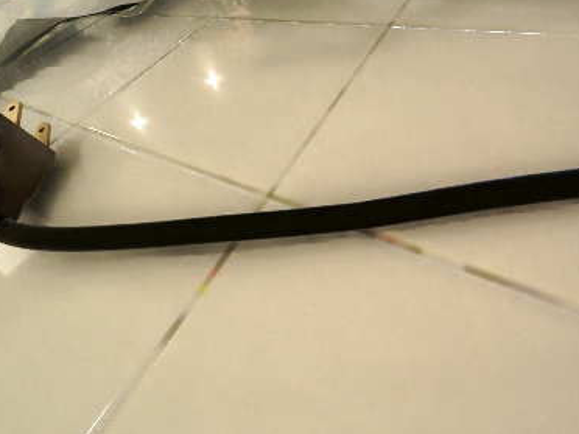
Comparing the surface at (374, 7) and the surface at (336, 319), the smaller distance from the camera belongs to the surface at (336, 319).
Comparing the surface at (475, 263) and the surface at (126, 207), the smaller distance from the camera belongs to the surface at (475, 263).
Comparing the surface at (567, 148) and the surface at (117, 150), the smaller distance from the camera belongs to the surface at (567, 148).
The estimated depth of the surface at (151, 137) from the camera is 11.6 cm.
